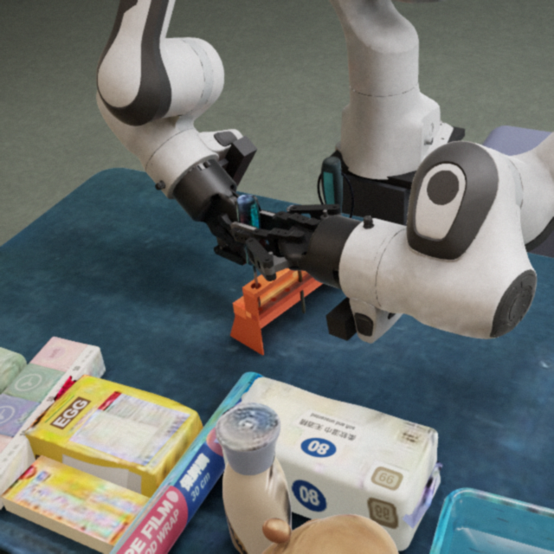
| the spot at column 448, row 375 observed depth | 1027 mm |
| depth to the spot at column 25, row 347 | 1140 mm |
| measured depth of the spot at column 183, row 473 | 880 mm |
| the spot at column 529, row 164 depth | 850 mm |
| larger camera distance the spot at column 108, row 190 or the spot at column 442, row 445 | the spot at column 108, row 190 |
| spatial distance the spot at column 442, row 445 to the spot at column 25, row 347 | 566 mm |
